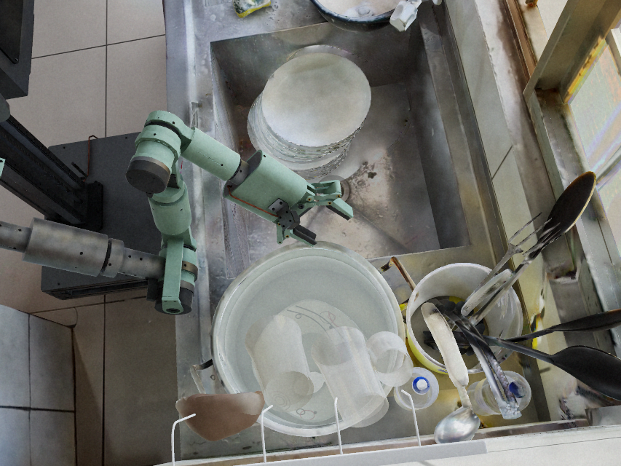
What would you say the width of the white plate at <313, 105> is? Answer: 10.6 inches
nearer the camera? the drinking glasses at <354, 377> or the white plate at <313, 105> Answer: the drinking glasses
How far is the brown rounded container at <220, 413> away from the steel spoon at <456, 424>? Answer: 14.5 inches
